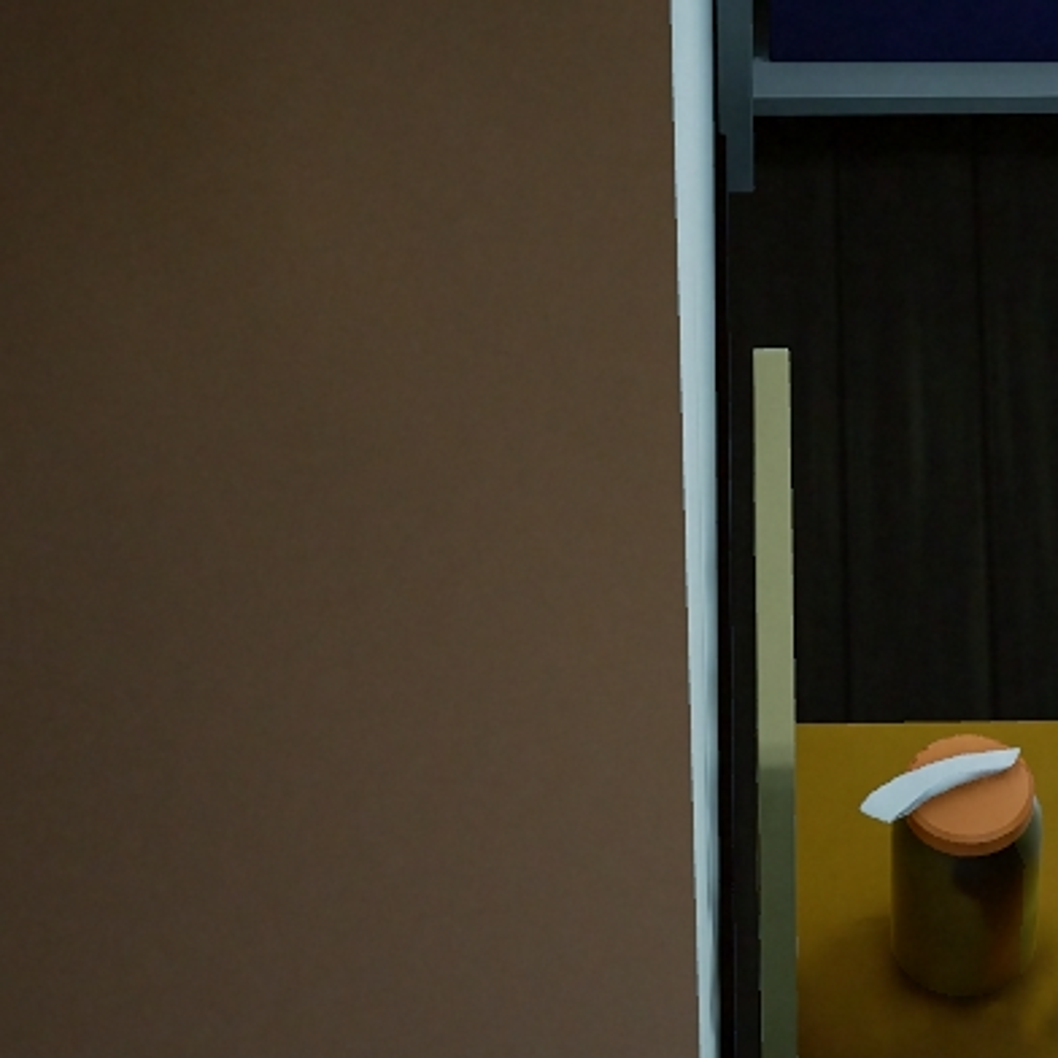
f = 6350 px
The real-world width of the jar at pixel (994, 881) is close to 10 cm.
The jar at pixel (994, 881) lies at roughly 442 cm from the camera.
